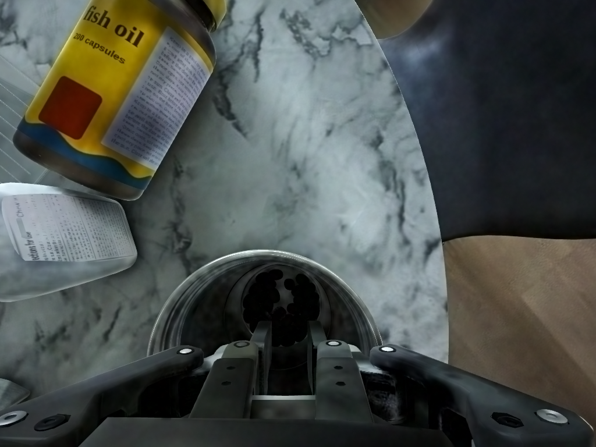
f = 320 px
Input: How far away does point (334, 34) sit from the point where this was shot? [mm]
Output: Close to 261 millimeters.
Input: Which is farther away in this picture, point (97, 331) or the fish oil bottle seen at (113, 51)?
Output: That's point (97, 331).
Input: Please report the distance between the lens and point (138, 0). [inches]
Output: Looks like 7.1 inches.
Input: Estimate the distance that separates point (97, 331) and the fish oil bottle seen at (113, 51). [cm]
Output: Close to 20.4 centimeters.
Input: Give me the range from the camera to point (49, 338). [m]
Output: Around 0.251 meters.
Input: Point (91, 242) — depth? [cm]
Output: 19.1 centimeters from the camera.
